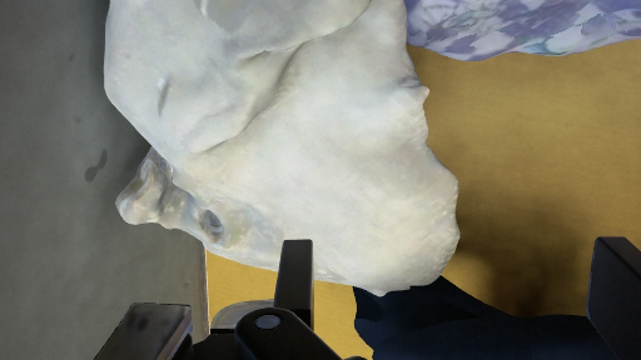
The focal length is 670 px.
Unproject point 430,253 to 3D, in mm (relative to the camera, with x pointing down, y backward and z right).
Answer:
(32, -289, 48)

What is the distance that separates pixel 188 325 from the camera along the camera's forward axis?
114 mm

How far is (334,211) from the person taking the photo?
0.280 metres

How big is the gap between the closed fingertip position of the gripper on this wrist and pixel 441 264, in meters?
0.129

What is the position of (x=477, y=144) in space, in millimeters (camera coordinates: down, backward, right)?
(-19, -358, 85)

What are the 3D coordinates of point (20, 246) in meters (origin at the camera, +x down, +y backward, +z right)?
(0.026, -0.263, -0.118)

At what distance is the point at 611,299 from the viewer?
0.494 ft

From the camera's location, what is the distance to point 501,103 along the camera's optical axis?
342 millimetres

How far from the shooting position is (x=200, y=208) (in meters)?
0.315

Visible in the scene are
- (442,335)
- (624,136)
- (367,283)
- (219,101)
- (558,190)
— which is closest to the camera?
(219,101)

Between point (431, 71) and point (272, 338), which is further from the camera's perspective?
point (431, 71)

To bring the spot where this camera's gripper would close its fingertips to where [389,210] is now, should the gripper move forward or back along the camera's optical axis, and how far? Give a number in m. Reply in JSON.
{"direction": "forward", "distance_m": 0.102}

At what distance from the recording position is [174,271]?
424 millimetres

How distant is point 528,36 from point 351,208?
0.320ft

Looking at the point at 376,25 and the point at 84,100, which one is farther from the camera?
the point at 84,100

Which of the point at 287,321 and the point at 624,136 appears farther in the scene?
the point at 624,136

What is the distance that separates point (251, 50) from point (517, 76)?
0.547 ft

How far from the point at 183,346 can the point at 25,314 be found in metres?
0.194

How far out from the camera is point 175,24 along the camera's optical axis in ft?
0.798

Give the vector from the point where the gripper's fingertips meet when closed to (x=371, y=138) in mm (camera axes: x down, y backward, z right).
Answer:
(-38, -89, -13)

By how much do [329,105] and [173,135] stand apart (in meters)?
0.068

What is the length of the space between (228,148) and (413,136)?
7.7cm

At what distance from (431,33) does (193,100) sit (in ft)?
0.304

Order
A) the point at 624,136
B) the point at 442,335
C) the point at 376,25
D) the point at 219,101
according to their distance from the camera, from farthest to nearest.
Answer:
the point at 624,136 → the point at 442,335 → the point at 219,101 → the point at 376,25

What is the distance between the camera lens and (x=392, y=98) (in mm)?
236

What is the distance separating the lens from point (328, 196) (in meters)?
0.277

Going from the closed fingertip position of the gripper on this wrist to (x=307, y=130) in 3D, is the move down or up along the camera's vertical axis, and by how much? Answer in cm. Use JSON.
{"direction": "up", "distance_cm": 4.1}
